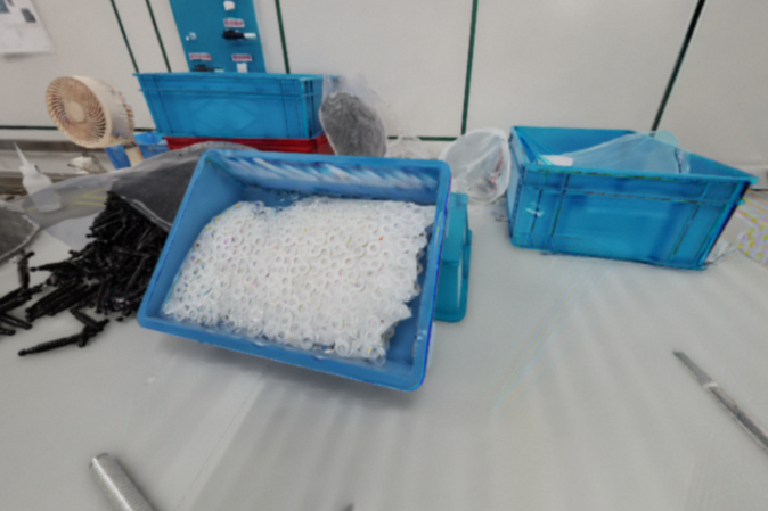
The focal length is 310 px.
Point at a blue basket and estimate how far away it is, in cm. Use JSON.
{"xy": [253, 181], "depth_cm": 33.8}
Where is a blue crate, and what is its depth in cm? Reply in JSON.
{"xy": [668, 230], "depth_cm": 36.3}
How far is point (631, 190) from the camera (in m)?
0.355
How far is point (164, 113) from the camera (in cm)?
61.8
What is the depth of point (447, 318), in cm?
30.6
